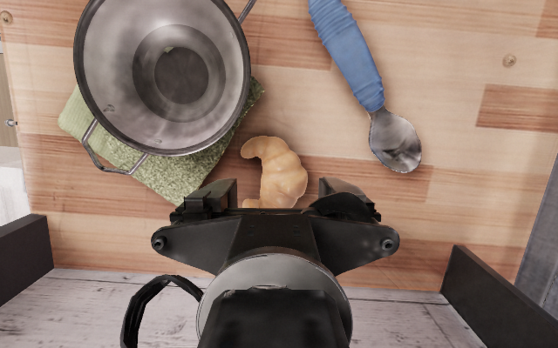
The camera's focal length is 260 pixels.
The image puts the croissant at 284,179 at a depth of 18 cm.
Weighing the spoon at 342,30 against the spot at pixel 55,109 for camera distance, the nearer is the spoon at 342,30.
As the crow flies, the spoon at 342,30 to the silver metal container at 111,45 is 14 cm.
From where the picture was taken, the silver metal container at 111,45 is about 16 cm away.
